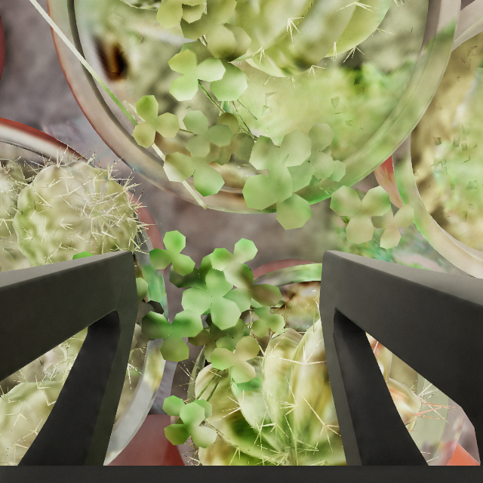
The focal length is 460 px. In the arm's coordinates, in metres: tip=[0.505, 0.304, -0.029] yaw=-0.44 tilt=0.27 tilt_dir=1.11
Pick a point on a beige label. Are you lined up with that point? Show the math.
Beige label: pixel (57, 32)
Going straight down, the gripper lands at: (228, 274)
Gap right in the image ≈ -0.034 m
Gap up in the image ≈ 0.051 m
Image right, in the arm's axes = (cos(yaw), sin(yaw)) = (cos(-0.44), sin(-0.44)) = (0.905, -0.426)
Image up, in the arm's axes = (-sin(yaw), cos(yaw)) = (0.426, 0.905)
Move = gap right * image right + gap up * image up = -0.034 * (0.905, -0.426) + 0.051 * (0.426, 0.905) = (-0.009, 0.061) m
Target = tip + move = (0.505, 0.304) + (-0.009, 0.061) = (0.496, 0.365) m
Distance to move = sqrt((-0.009)^2 + 0.061^2) = 0.062 m
Lined up (within 0.02 m)? 0.062 >= 0.02, so no
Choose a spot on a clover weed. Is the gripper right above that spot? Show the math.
Clover weed: pixel (219, 281)
Going straight down, the gripper lands at: (228, 274)
Gap right in the image ≈ -0.002 m
Gap up in the image ≈ -0.002 m
Image right, in the arm's axes = (cos(yaw), sin(yaw)) = (cos(-0.44), sin(-0.44)) = (0.905, -0.426)
Image up, in the arm's axes = (-sin(yaw), cos(yaw)) = (0.426, 0.905)
Move = gap right * image right + gap up * image up = -0.002 * (0.905, -0.426) + (-0.002) * (0.426, 0.905) = (-0.003, -0.001) m
Target = tip + move = (0.505, 0.304) + (-0.003, -0.001) = (0.502, 0.303) m
Distance to move = sqrt((-0.003)^2 + (-0.001)^2) = 0.003 m
Lined up (within 0.02 m)? 0.003 < 0.02, so yes
